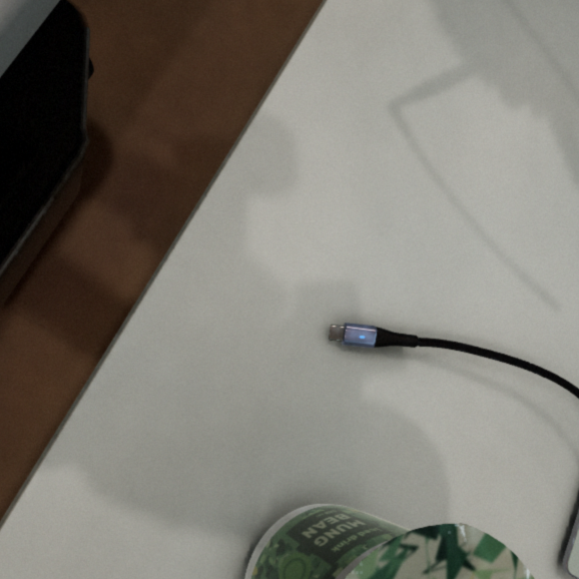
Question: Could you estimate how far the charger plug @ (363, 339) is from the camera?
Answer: 290 mm

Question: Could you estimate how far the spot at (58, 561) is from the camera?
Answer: 240 mm

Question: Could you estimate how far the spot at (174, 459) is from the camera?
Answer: 260 mm

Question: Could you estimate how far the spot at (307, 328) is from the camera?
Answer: 290 mm

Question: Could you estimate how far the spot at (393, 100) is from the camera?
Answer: 323 mm

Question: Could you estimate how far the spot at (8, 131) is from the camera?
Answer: 645 mm

